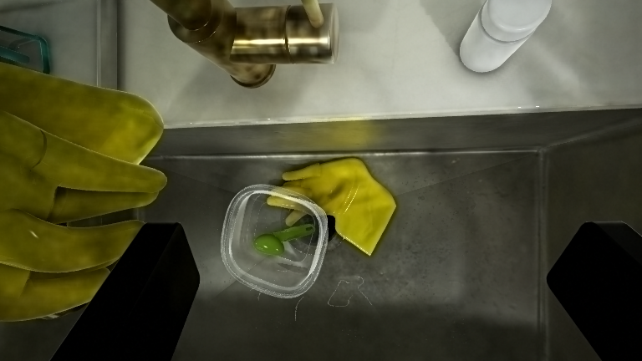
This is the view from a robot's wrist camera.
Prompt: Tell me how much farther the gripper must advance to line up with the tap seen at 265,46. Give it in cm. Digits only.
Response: 17.0

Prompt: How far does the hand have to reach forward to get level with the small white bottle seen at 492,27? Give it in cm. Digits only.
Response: 14.9

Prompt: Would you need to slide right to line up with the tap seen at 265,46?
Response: no

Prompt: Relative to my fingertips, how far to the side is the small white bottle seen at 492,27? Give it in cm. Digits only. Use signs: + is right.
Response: +9.5

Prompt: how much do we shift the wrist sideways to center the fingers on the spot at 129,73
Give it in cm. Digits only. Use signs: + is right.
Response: -21.6

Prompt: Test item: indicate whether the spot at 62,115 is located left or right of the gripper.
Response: left

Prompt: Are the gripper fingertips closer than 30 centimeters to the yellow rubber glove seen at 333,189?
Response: no

